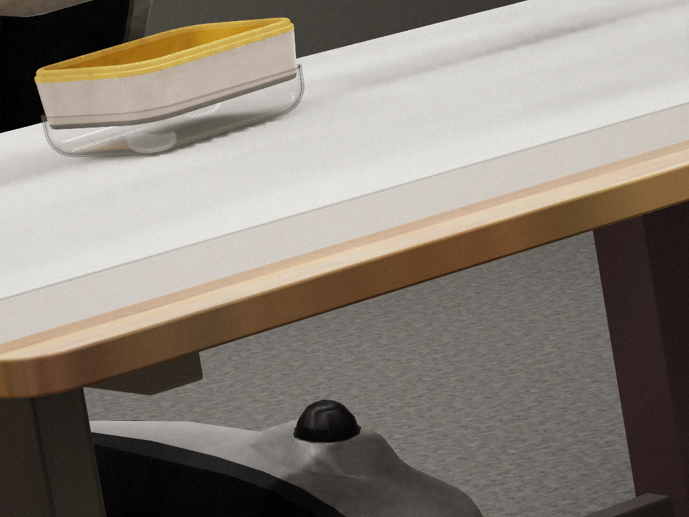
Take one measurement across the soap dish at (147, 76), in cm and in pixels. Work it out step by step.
Actual span ≈ 14.1 cm
Edges: (42, 103), (293, 31)
Span in pixels = √((293 - 42)² + (103 - 31)²) = 261 px
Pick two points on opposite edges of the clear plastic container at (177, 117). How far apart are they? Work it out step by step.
Actual span ≈ 14.1 cm
Edges: (48, 143), (303, 92)
Span in pixels = √((303 - 48)² + (143 - 92)²) = 260 px
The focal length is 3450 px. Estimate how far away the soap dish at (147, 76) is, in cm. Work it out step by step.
Depth = focal length × actual span / span in pixels = 3450 × 14.1 / 261 = 186.4 cm
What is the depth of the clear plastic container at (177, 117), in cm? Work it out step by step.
Depth = focal length × actual span / span in pixels = 3450 × 14.1 / 260 = 187.1 cm
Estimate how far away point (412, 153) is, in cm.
164.3
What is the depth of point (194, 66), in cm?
179.8
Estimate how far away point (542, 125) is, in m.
1.661
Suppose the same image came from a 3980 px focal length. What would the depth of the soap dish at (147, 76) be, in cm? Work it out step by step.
Depth = focal length × actual span / span in pixels = 3980 × 14.1 / 261 = 215.0 cm
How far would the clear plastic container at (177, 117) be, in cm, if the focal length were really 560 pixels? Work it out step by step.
Depth = focal length × actual span / span in pixels = 560 × 14.1 / 260 = 30.4 cm
